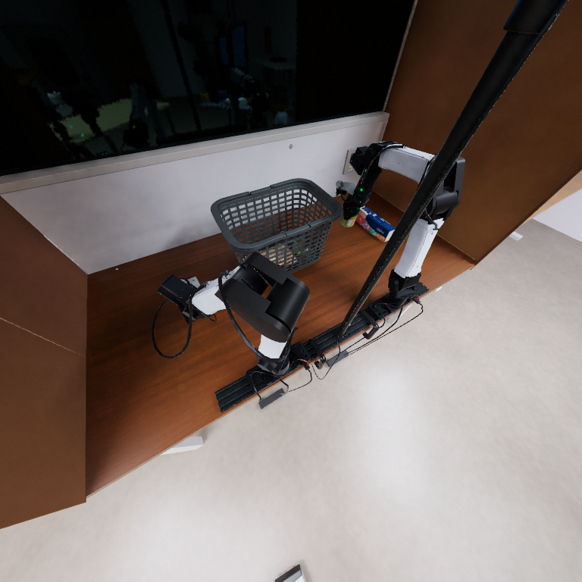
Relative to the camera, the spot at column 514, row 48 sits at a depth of 175 millimeters.
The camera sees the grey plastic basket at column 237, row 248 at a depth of 613 millimeters.
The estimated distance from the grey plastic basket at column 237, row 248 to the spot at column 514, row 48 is 572 millimeters.
